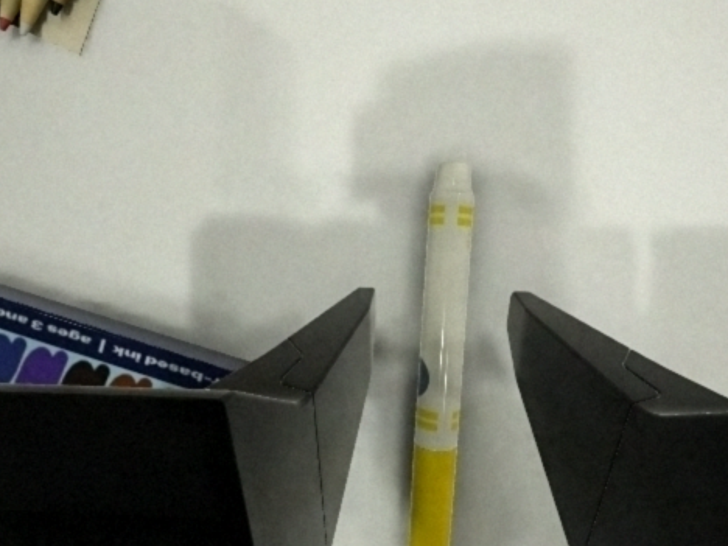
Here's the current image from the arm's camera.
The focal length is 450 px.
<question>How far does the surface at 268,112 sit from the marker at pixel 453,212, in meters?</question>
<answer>0.075 m</answer>
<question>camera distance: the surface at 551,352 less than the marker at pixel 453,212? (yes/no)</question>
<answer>yes</answer>
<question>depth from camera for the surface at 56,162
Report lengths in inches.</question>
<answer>6.8 in</answer>
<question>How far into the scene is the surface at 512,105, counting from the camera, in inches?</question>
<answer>5.9 in</answer>
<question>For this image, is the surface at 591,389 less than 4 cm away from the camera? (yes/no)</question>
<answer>no</answer>
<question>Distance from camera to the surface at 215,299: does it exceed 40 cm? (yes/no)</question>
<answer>no</answer>
